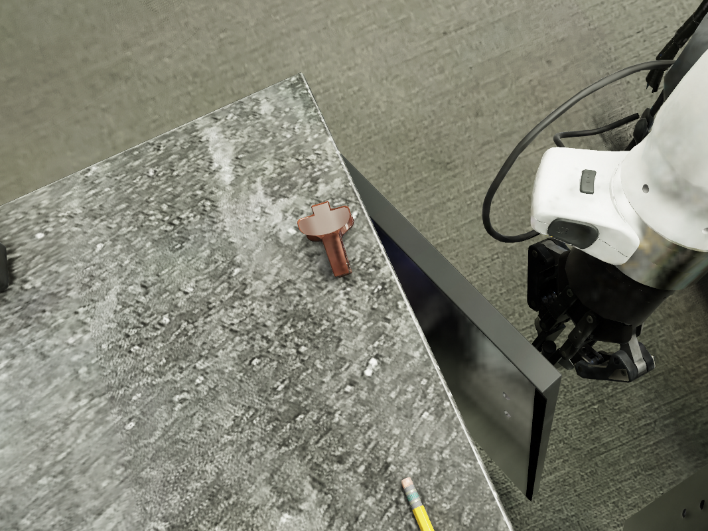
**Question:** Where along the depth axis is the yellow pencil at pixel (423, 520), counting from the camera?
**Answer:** 500 mm

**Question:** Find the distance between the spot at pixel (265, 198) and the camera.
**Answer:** 618 mm

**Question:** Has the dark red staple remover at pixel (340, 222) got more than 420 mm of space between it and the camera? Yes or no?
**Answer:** yes

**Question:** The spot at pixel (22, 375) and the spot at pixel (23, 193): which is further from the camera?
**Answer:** the spot at pixel (23, 193)

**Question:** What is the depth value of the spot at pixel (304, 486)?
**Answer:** 529 mm

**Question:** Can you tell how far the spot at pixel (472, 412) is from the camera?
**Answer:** 1019 mm

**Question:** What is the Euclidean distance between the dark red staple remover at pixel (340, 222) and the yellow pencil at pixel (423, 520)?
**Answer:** 205 mm

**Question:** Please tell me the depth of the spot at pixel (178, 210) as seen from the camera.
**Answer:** 629 mm

